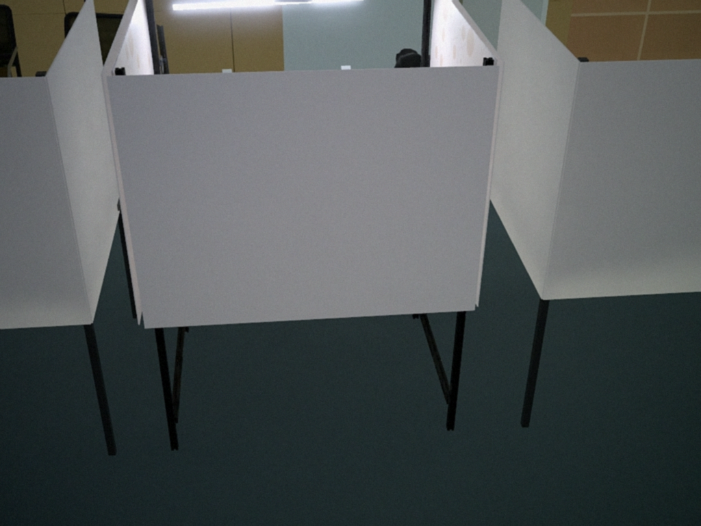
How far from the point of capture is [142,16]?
139.56 inches

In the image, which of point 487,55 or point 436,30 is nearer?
point 487,55

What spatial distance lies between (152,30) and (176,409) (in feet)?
5.386

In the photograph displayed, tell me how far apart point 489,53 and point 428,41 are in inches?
38.72

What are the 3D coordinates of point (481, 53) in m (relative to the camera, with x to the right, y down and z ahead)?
(0.468, -0.747, 3.083)

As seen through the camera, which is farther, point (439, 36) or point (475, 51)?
point (439, 36)

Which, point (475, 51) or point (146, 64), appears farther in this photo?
point (146, 64)

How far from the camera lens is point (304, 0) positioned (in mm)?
3645

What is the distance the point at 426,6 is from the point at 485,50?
2.927ft

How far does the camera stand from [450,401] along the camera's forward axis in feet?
12.231

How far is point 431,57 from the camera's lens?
3.924m

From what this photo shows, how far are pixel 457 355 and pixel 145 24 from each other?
75.22 inches

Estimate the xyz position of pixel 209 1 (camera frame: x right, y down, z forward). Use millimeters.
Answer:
(-601, -1118, 3686)

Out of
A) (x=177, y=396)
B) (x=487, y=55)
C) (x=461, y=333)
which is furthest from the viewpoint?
(x=177, y=396)

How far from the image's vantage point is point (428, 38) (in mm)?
3908

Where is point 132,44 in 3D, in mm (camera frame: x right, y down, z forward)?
(-815, -818, 3229)

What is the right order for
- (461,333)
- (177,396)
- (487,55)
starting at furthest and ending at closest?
(177,396) → (461,333) → (487,55)

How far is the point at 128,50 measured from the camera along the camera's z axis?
123.06 inches

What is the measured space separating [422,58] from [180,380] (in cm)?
182.5

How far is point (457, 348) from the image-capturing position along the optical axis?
3569 millimetres

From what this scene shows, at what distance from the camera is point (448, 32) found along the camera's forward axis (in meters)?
3.575

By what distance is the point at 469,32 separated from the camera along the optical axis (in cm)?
322.6

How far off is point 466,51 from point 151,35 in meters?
1.399
